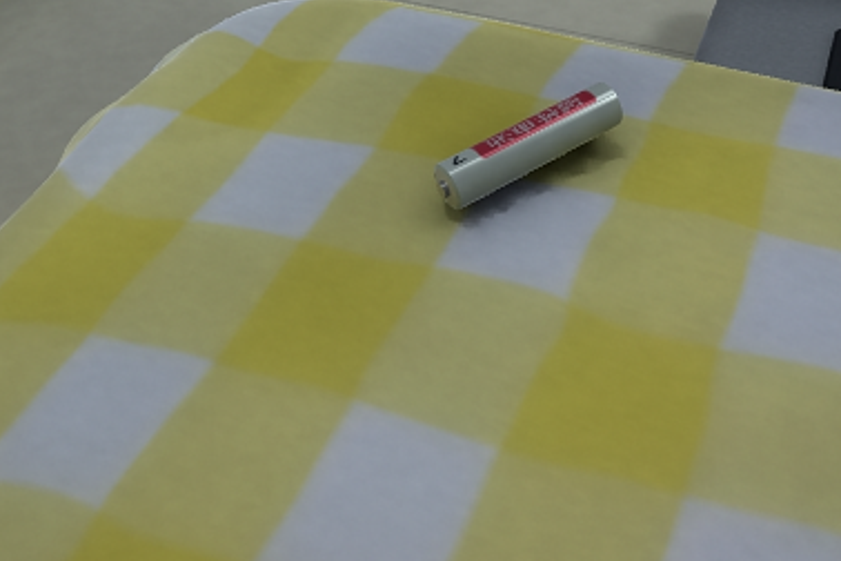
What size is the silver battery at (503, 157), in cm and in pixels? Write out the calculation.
Real size ≈ 4.5 cm
Edge pixels: (438, 192), (618, 98)
Apparent size = √((618 − 438)² + (192 − 98)²) = 203 px
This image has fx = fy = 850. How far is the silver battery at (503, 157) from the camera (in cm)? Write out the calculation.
Distance from the camera = focal length × real size / apparent size = 850 × 4.5 / 203 = 18.8 cm
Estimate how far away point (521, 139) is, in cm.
17.6
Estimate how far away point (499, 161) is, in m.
0.174
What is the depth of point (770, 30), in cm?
91.6
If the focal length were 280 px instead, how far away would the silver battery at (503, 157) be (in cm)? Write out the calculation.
Distance from the camera = focal length × real size / apparent size = 280 × 4.5 / 203 = 6.2 cm
